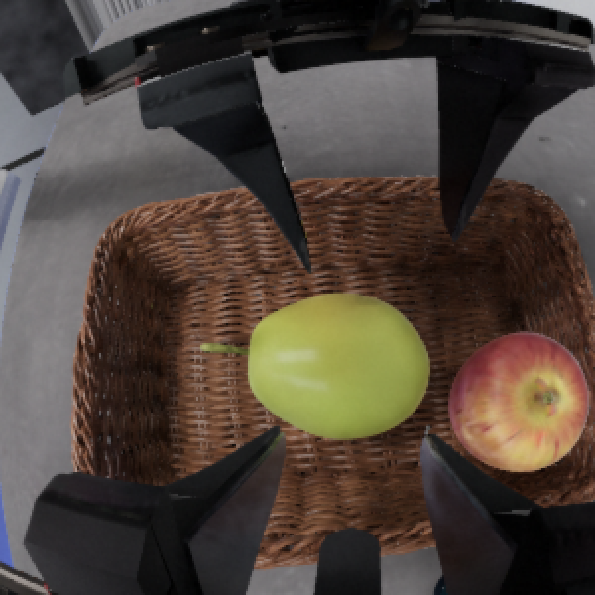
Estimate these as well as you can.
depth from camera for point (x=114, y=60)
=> 9.1 centimetres
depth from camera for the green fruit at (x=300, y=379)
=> 15.6 centimetres
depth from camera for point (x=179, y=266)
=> 24.4 centimetres
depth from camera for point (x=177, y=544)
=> 6.1 centimetres
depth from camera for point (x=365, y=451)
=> 20.8 centimetres
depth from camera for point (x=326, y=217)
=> 22.8 centimetres
